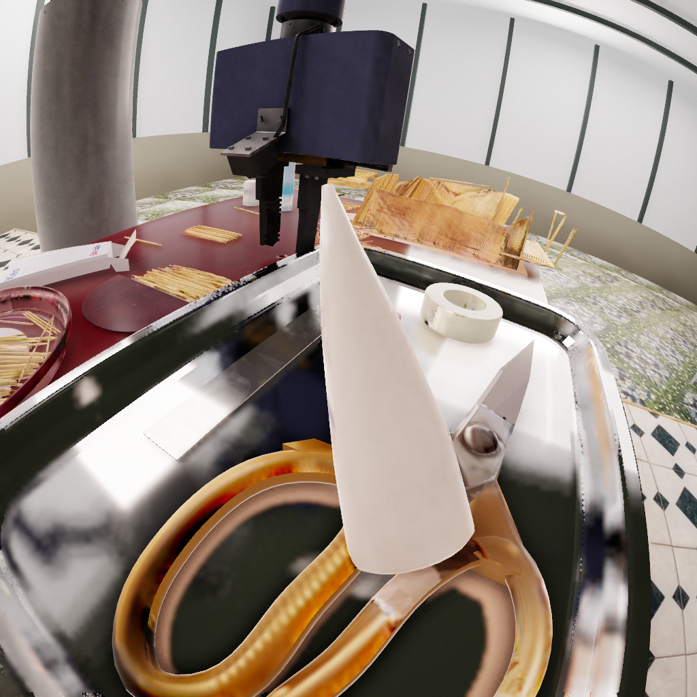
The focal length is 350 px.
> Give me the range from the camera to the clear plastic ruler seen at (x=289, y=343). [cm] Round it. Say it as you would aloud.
sixteen centimetres
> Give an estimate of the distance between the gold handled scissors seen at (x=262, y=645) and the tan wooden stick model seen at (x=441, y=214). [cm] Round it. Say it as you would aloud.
thirty-five centimetres
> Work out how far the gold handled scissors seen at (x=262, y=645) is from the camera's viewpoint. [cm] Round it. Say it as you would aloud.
five centimetres
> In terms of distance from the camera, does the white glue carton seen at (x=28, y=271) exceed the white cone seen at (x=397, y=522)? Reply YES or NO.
YES
